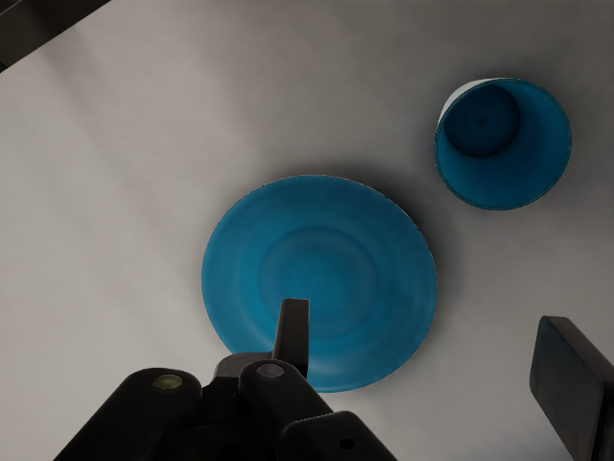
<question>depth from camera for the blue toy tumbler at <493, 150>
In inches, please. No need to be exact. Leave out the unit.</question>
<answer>10</answer>
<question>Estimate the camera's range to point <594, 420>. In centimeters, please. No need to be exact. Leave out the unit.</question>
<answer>13</answer>
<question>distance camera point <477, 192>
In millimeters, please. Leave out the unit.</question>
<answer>213</answer>
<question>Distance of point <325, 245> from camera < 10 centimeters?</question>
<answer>No</answer>
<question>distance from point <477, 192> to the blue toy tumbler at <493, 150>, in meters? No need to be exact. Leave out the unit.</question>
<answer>0.04</answer>
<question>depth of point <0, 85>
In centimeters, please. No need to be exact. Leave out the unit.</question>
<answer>27</answer>
